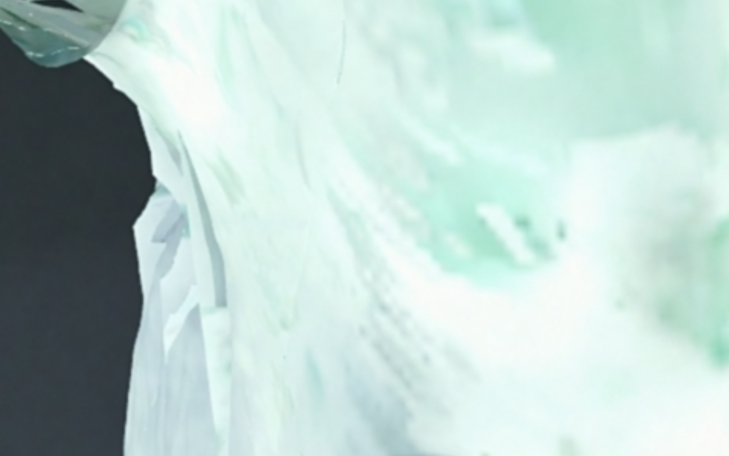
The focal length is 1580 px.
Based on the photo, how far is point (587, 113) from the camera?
0.418 ft

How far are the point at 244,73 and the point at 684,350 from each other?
5.0 centimetres

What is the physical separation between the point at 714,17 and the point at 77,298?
0.671 feet

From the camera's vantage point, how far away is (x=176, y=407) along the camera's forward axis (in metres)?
0.21

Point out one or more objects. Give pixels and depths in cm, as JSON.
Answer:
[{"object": "crumpled white cloth", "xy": [514, 136], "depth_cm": 13.1}]

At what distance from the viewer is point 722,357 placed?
0.14 metres

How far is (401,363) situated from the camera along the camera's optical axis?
0.470ft

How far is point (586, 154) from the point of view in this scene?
130 millimetres

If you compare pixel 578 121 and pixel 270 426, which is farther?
pixel 270 426

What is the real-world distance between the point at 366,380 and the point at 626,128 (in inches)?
1.41

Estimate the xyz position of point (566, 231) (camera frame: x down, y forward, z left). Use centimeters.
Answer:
(0.0, 13.4, -1.7)

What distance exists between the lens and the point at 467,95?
5.12 inches

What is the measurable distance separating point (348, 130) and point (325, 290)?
0.057 ft

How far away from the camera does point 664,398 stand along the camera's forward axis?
0.14 meters

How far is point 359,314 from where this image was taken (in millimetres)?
146

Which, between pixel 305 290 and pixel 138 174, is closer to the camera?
pixel 305 290

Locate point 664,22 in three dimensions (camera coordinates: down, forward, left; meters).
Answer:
(-0.016, 0.125, -0.024)

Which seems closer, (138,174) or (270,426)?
(270,426)
